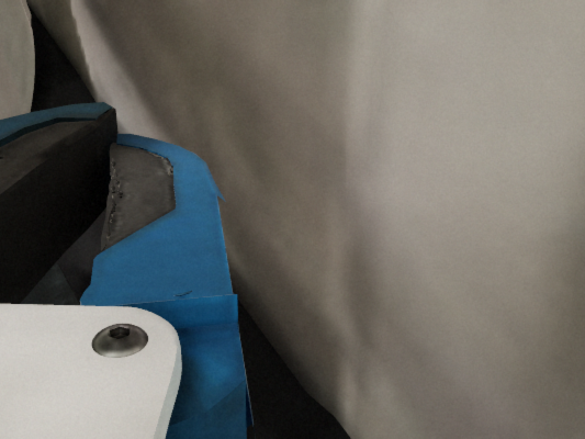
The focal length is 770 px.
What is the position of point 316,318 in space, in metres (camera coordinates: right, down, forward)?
(0.011, 0.047, 0.363)

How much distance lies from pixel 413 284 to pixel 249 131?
4.22 inches

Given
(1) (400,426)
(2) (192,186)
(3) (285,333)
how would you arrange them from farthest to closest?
(3) (285,333) > (1) (400,426) > (2) (192,186)

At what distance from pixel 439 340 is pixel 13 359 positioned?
177 mm

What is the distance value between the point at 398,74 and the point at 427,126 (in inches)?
0.62

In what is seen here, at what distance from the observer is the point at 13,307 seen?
0.369 ft

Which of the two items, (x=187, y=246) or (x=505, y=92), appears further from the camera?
(x=505, y=92)

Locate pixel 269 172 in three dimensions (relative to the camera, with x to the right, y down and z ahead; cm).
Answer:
(-1.0, -2.0, 32.4)

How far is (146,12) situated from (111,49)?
0.354 feet

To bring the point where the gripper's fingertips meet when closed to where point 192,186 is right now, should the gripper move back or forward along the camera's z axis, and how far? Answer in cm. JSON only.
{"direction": "back", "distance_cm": 4.2}

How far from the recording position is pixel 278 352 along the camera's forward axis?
46.2 centimetres

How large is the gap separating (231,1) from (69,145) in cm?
12.2

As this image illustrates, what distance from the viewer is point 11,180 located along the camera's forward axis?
0.156 meters

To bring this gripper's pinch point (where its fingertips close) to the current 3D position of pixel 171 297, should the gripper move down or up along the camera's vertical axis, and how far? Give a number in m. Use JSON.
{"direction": "down", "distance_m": 0.028}

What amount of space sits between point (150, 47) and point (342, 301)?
0.556 feet

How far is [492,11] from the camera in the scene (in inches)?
6.21

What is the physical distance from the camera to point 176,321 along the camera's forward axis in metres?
0.119

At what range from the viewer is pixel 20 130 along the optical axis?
17.3 centimetres

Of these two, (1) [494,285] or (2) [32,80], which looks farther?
(2) [32,80]

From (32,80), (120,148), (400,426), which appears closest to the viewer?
(120,148)

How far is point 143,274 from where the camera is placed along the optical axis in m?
0.125

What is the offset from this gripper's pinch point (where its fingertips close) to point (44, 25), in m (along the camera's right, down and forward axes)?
(-0.162, -0.144, 0.435)

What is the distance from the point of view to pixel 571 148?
15.6 cm

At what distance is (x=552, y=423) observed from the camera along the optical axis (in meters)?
0.215

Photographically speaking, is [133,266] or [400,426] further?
[400,426]

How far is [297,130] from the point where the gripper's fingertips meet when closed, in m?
0.088

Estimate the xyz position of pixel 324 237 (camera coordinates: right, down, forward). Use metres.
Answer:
(0.013, 0.007, 0.303)
